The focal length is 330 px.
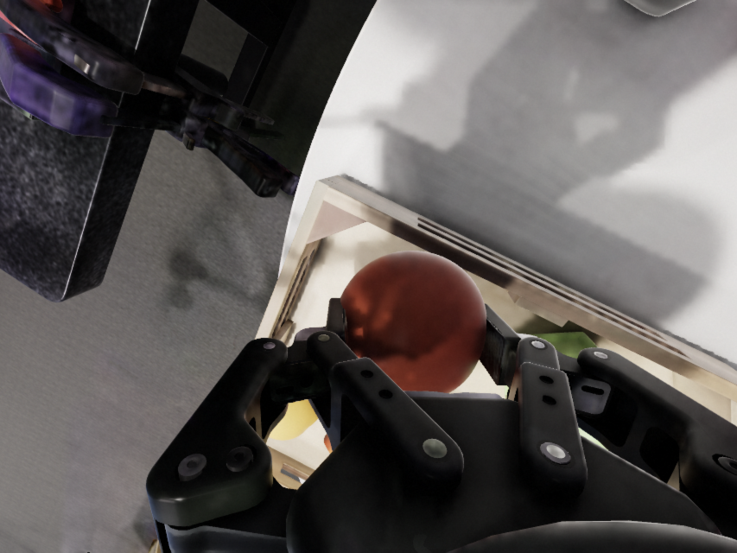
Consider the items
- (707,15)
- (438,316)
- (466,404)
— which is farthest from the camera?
(707,15)

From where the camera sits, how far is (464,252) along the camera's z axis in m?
0.189

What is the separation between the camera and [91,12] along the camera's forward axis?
0.186m

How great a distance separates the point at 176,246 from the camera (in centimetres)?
110.5

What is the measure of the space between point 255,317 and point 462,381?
111.8cm

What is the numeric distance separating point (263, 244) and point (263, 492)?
1058mm

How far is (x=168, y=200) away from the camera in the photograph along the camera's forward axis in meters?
1.051

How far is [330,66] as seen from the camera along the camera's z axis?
0.868 metres

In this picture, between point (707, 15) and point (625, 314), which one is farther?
point (625, 314)

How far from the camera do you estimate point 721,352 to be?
0.806 ft

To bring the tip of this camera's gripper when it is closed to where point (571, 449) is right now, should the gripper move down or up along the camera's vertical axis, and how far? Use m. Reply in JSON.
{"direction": "down", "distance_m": 0.018}

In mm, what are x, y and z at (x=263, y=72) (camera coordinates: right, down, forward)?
(-265, -504, 800)

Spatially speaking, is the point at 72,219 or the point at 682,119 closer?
the point at 682,119

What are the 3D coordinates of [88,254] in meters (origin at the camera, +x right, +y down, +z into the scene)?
(-0.231, -0.018, 0.256)

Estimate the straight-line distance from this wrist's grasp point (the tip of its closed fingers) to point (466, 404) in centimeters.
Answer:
8.1

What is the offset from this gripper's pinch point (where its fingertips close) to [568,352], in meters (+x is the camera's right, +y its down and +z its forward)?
(0.114, 0.033, 0.060)

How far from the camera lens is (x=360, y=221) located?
190mm

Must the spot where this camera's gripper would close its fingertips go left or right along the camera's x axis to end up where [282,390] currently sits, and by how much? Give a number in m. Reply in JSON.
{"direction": "left", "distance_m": 0.047}

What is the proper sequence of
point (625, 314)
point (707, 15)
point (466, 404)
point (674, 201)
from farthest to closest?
1. point (625, 314)
2. point (674, 201)
3. point (707, 15)
4. point (466, 404)

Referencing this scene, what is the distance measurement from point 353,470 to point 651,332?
0.812 feet

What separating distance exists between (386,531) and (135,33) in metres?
0.270

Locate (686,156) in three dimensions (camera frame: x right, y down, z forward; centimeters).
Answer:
(18.5, -7.0, 20.8)

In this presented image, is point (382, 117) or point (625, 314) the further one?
point (625, 314)

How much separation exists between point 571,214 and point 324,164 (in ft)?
0.553

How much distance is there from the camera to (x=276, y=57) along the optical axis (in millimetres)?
874

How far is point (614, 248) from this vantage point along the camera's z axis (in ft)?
0.757

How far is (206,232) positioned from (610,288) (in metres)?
1.106
